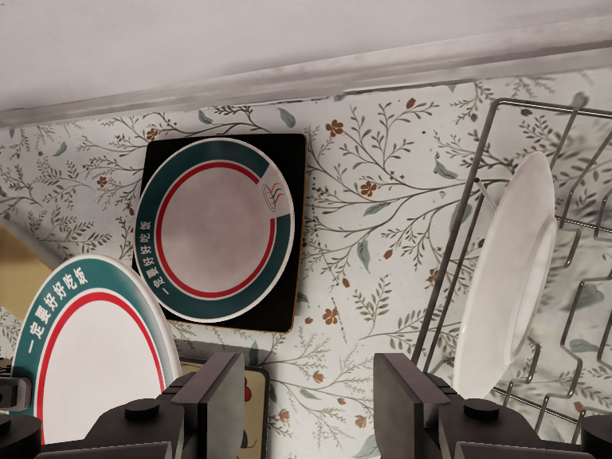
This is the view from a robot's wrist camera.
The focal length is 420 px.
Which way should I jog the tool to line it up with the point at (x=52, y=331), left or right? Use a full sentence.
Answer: The lateral correction needed for the point at (x=52, y=331) is to the left.
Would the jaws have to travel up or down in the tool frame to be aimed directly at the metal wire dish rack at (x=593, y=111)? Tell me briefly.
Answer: Shift up.
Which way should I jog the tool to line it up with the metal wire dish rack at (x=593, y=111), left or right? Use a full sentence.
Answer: The lateral correction needed for the metal wire dish rack at (x=593, y=111) is to the right.
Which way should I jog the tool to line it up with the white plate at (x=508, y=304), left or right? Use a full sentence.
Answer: The lateral correction needed for the white plate at (x=508, y=304) is to the right.
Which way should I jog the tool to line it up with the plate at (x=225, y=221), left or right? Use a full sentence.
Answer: The lateral correction needed for the plate at (x=225, y=221) is to the left.
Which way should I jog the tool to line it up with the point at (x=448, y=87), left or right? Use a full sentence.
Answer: The lateral correction needed for the point at (x=448, y=87) is to the right.
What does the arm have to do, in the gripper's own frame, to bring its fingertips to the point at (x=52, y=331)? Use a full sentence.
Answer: Move the gripper 18.2 cm to the left, 2.3 cm down and 20.2 cm forward.
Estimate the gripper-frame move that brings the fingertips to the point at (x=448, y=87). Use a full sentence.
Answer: It's 13.7 cm to the right, 19.1 cm up and 29.8 cm forward.
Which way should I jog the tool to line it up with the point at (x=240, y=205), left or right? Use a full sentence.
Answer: The lateral correction needed for the point at (x=240, y=205) is to the left.
